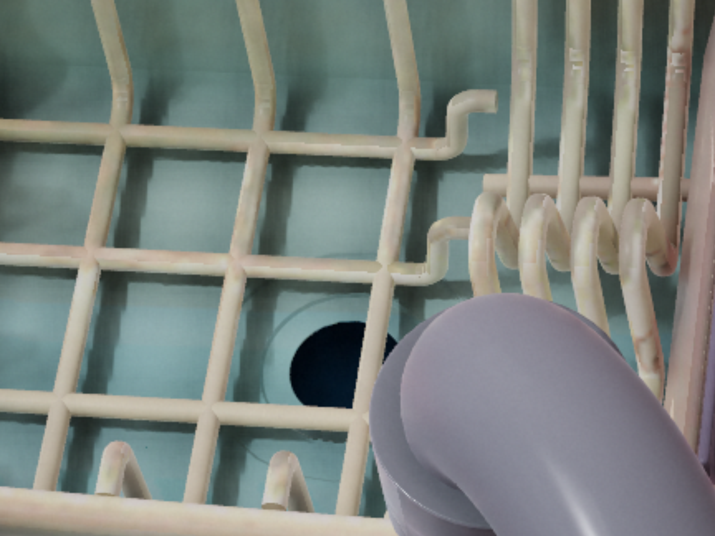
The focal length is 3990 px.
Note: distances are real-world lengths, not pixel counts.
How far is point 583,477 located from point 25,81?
1.203 feet

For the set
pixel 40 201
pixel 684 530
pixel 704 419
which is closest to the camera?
pixel 684 530

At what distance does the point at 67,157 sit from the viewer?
2.447 ft

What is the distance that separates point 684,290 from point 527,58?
2.50 inches

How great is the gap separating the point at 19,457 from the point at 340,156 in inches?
3.28

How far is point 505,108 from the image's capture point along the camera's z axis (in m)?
0.736

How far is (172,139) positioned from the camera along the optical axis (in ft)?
2.413

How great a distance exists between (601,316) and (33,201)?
12.6 cm

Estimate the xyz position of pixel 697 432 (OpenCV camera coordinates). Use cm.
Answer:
(5.3, 2.6, 62.5)

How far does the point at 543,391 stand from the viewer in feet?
1.334

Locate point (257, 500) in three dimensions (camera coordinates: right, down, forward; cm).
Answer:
(-1.8, 4.1, 70.0)

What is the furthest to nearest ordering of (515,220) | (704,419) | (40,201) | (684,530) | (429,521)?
(40,201), (515,220), (704,419), (429,521), (684,530)

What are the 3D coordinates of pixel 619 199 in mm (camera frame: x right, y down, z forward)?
(46, -12, 695)

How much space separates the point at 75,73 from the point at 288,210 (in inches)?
1.99

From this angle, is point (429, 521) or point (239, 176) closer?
point (429, 521)

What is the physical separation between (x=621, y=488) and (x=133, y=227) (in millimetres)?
345

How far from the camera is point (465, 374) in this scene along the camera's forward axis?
1.356 ft

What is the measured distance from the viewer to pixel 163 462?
707 millimetres

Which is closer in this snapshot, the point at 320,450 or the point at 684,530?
the point at 684,530

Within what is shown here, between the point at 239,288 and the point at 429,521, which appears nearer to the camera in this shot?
the point at 429,521

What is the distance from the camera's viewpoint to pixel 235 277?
717 millimetres

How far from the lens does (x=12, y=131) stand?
0.741 meters

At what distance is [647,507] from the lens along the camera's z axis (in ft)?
1.305
